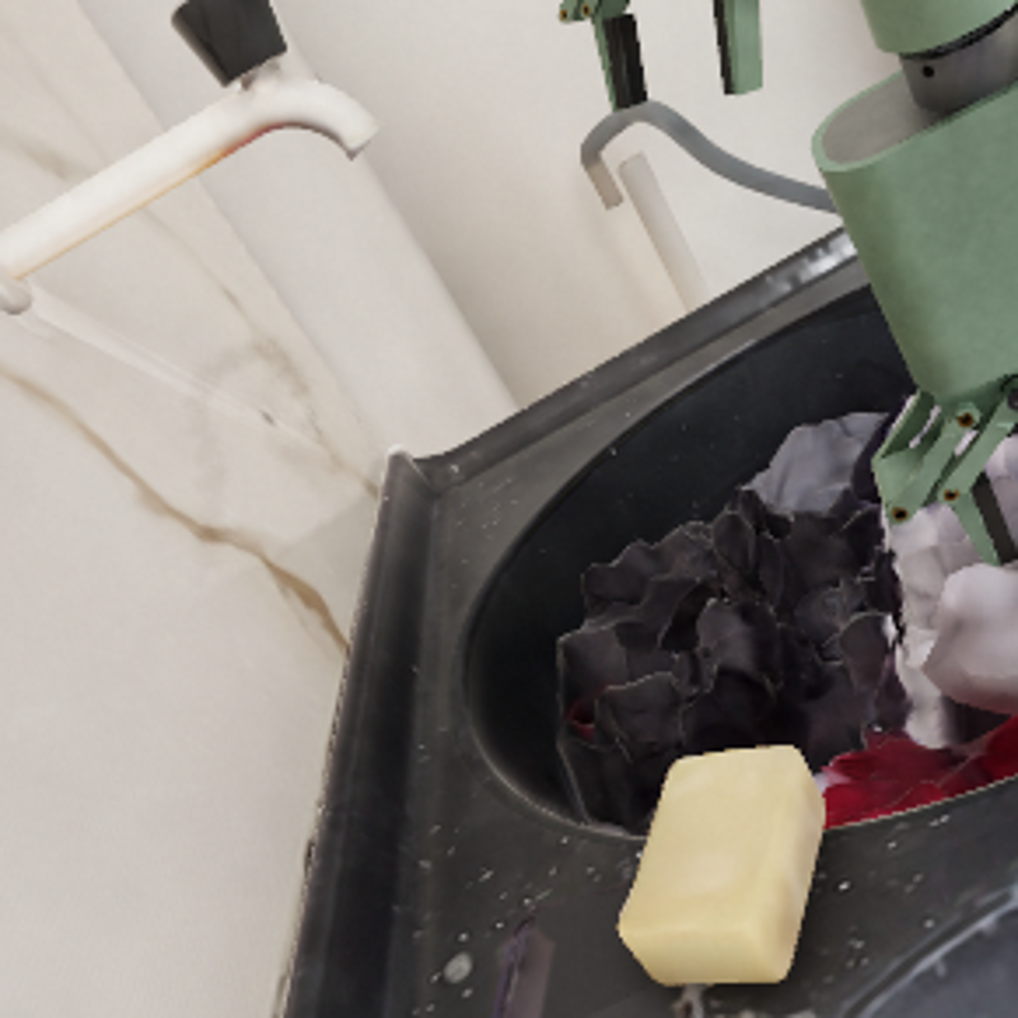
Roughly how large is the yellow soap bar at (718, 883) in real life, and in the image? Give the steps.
Physical span ≈ 7.5 cm
Edges: (696, 982), (750, 749)
Span in pixels = √((750 - 696)² + (982 - 749)²) = 239 px
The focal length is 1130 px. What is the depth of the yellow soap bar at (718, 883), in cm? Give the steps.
Distance = focal length · physical span / span in pixels = 1130 · 7.5 / 239 = 35.5 cm
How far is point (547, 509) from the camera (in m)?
0.696
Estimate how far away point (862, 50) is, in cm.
145.3
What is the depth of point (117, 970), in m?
0.305
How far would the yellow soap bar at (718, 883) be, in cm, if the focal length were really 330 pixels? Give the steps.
Distance = focal length · physical span / span in pixels = 330 · 7.5 / 239 = 10.4 cm
